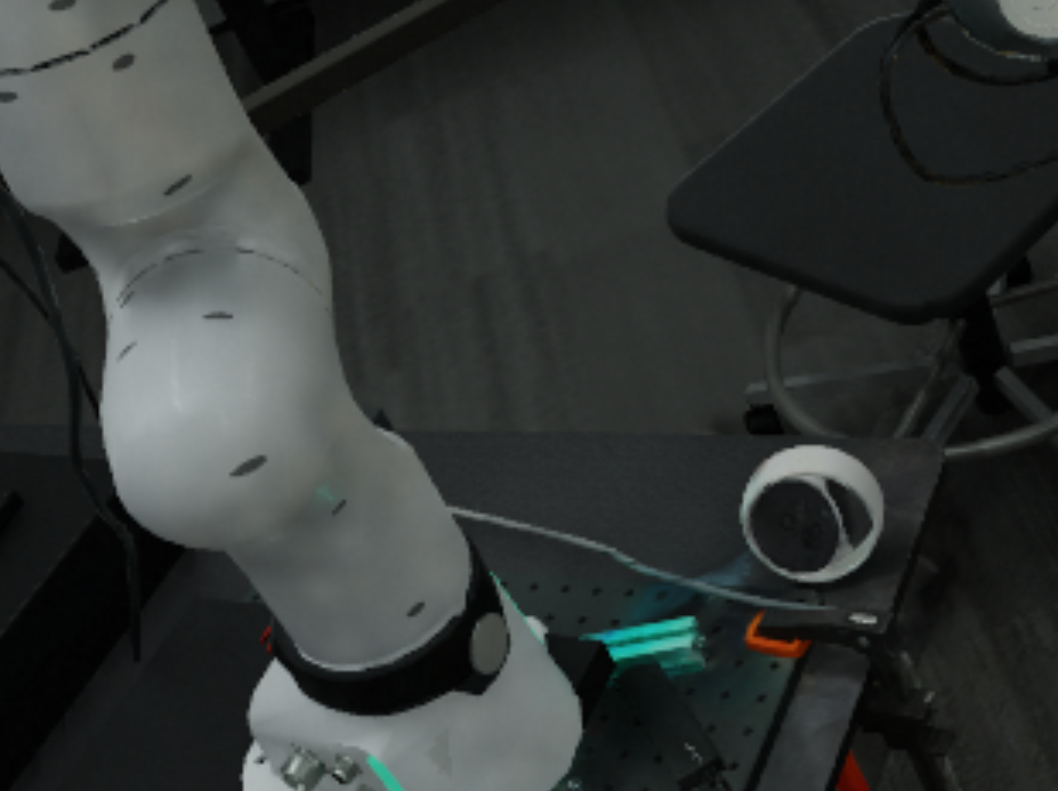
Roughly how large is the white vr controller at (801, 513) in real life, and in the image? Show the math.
Actual size ≈ 9.2 cm
Endpoints: (739, 513), (882, 513)
Apparent size = 882 - 739 = 143 px
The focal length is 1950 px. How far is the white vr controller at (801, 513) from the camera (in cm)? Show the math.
Depth = focal length * actual size / apparent size = 1950 * 9.2 / 143 = 125.5 cm
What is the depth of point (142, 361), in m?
0.901
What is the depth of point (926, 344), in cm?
261.6
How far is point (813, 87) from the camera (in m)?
2.226
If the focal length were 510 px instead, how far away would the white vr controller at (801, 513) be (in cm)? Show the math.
Depth = focal length * actual size / apparent size = 510 * 9.2 / 143 = 32.8 cm
